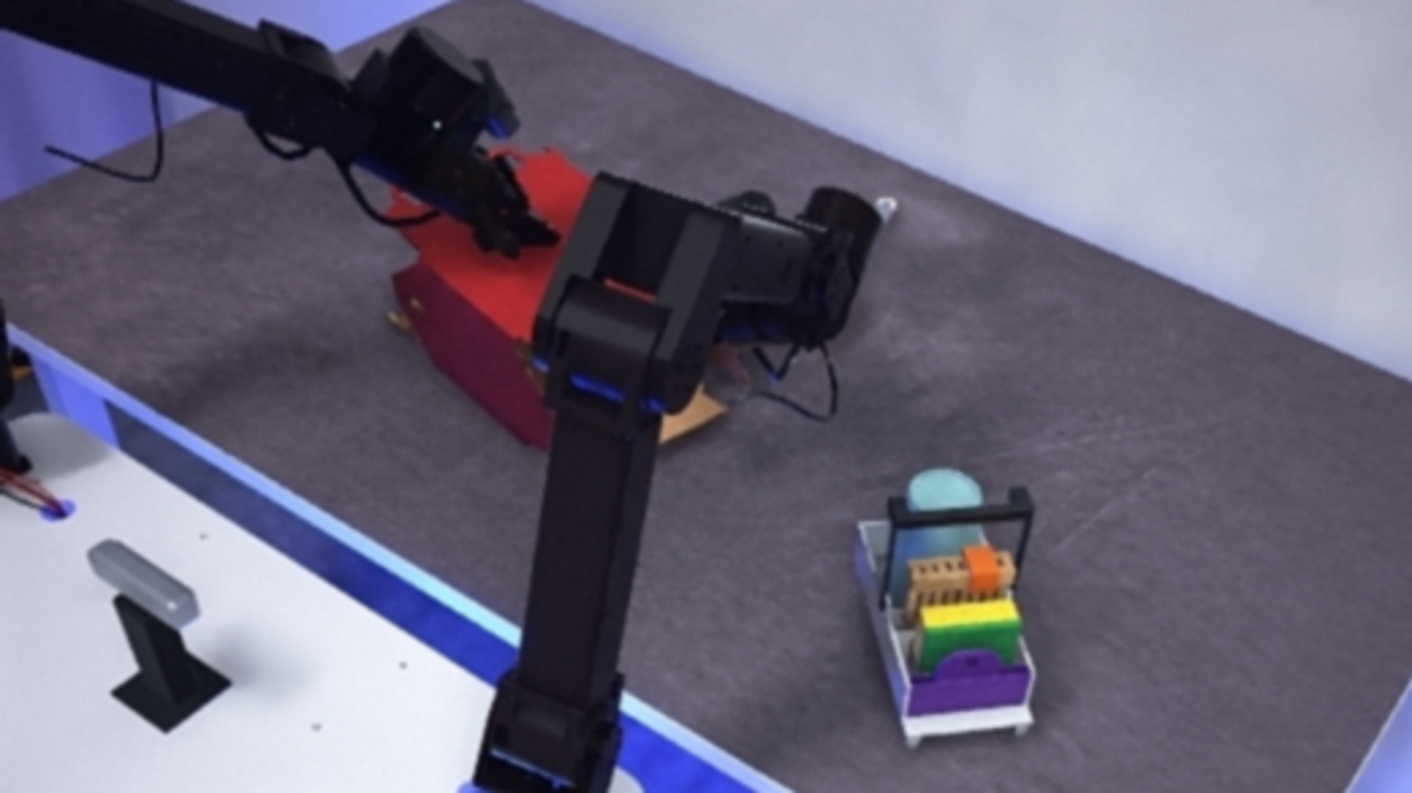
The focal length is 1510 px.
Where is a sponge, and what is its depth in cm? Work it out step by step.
Location: (965, 628)
Edges: (912, 641), (1020, 631)
Apparent size = √((1020 - 912)² + (641 - 631)²) = 108 px
Real size ≈ 7.9 cm
Distance from the camera = focal length · real size / apparent size = 1510 · 7.9 / 108 = 110.5 cm
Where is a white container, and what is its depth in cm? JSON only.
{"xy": [935, 710], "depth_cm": 112.1}
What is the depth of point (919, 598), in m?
1.13
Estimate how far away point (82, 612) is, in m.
1.15
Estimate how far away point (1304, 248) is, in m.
1.50
